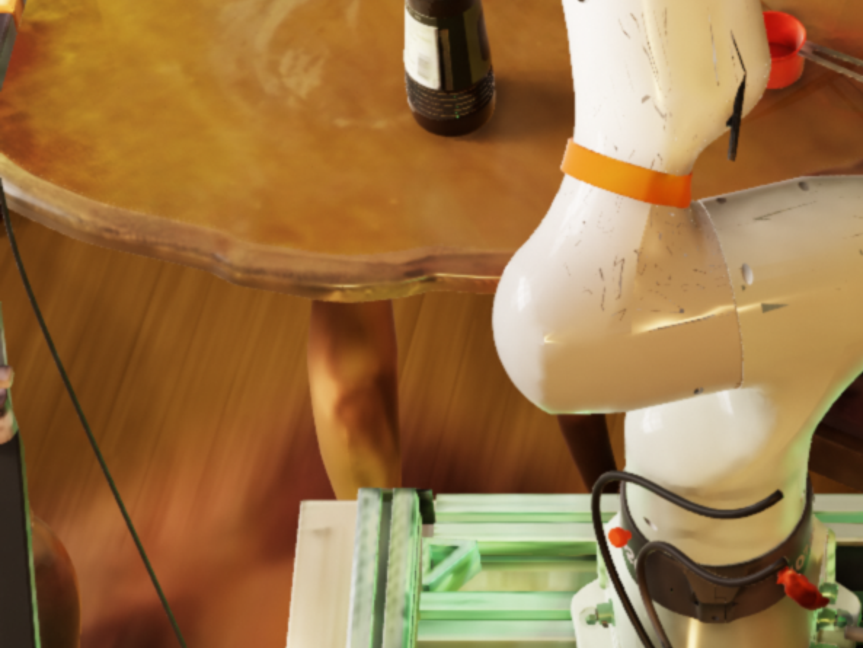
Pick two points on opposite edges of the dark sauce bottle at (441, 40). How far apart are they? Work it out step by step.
Real span ≈ 6.2 cm
Edges: (404, 44), (487, 36)
Span in the image = √((487 - 404)² + (44 - 36)²) = 83 px
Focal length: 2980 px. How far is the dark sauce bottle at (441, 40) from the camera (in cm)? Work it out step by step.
Depth = focal length × real span / span in the image = 2980 × 6.2 / 83 = 222.6 cm
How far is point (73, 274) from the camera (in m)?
3.187
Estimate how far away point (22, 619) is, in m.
1.557
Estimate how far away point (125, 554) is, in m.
2.953
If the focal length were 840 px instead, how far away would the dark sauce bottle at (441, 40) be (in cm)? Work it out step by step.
Depth = focal length × real span / span in the image = 840 × 6.2 / 83 = 62.7 cm
